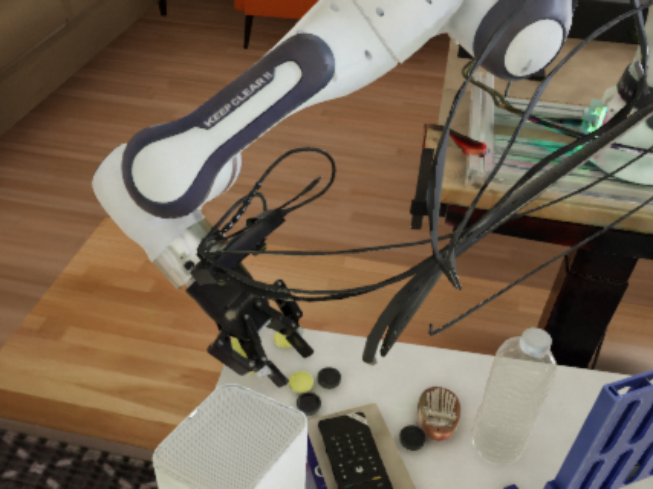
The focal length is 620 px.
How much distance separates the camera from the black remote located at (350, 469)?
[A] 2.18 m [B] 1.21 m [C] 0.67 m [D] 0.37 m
[C] 0.67 m
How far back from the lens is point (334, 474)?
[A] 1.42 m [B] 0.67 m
[B] 0.67 m
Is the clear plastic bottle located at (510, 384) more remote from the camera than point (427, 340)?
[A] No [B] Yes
[A] No
